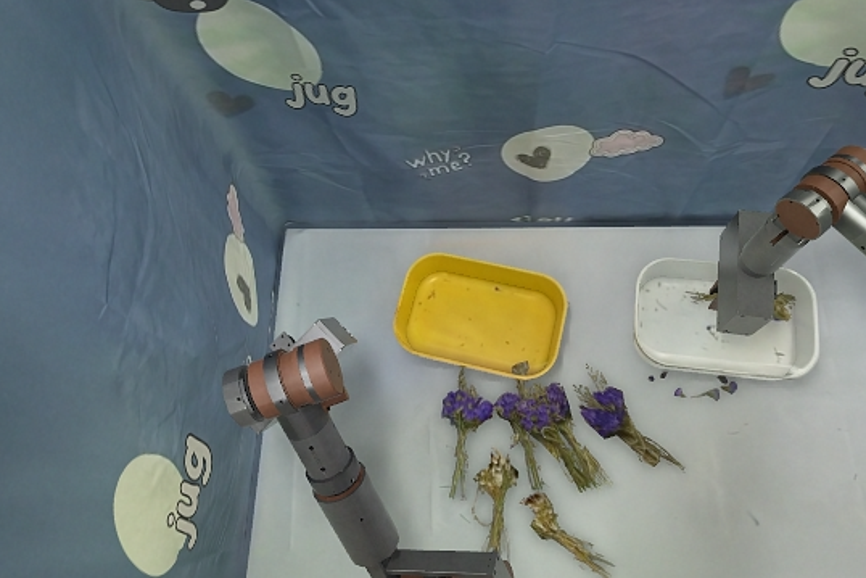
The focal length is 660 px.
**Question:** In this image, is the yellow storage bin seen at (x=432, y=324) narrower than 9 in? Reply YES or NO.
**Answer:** YES.

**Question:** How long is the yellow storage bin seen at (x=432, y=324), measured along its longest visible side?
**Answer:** Approximately 9.7 in.

